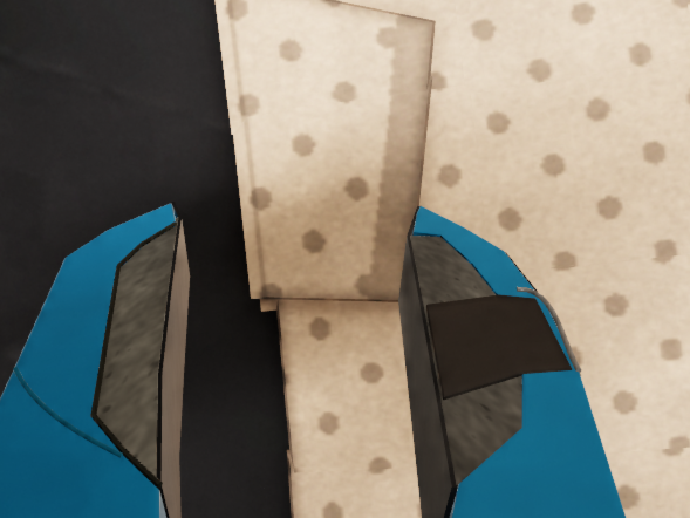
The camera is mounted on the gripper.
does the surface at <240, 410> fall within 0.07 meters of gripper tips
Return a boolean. False
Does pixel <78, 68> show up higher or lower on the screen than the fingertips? Higher.
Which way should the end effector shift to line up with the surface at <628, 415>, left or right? Right.
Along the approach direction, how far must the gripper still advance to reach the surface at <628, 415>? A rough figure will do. 4 centimeters.
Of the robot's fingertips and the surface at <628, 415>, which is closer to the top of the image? The robot's fingertips.
